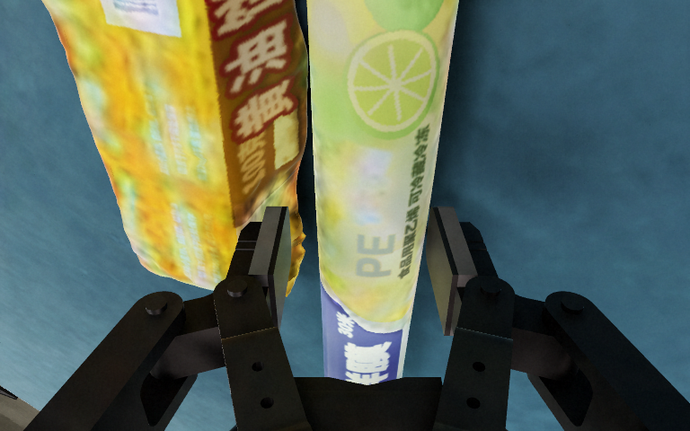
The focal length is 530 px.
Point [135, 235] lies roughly 8 centimeters from the fingertips.
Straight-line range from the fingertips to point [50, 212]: 20 centimeters.
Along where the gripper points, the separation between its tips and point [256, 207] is 1 centimeter.
